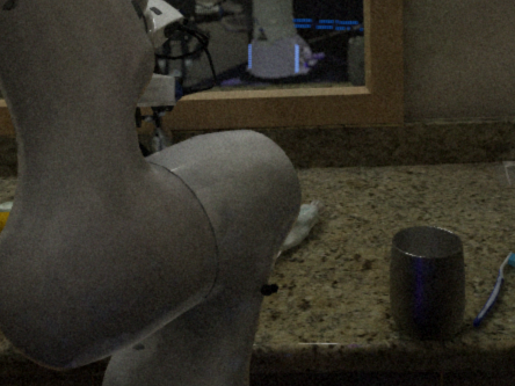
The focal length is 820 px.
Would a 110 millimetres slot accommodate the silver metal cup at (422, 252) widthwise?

Yep.

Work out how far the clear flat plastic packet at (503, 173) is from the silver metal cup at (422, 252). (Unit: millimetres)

470 millimetres.

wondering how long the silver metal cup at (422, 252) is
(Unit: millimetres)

131 millimetres.

